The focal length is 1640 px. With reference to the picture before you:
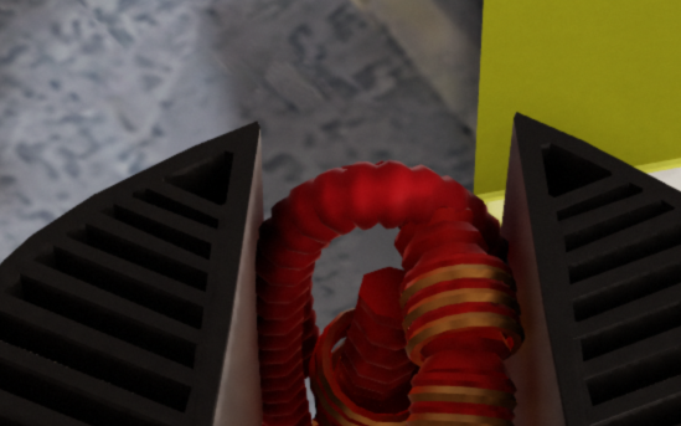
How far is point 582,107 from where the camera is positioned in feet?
0.498

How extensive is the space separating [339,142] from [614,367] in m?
0.096

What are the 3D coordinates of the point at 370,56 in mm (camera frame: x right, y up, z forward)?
(3, 17, 180)

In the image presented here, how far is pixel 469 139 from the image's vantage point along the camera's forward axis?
0.617ft

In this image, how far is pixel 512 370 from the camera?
11.4cm

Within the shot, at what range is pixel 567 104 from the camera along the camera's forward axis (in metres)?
0.152

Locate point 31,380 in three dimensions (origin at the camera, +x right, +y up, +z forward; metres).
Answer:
(-0.018, -0.010, 0.098)

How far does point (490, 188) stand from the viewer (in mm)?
147

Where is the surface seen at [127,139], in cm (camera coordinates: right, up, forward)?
(-2.4, 0.8, 18.9)

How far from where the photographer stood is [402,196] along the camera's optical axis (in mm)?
108

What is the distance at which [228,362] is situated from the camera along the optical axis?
100 millimetres

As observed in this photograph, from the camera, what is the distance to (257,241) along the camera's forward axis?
11.5 cm

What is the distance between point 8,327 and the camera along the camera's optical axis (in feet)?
0.333
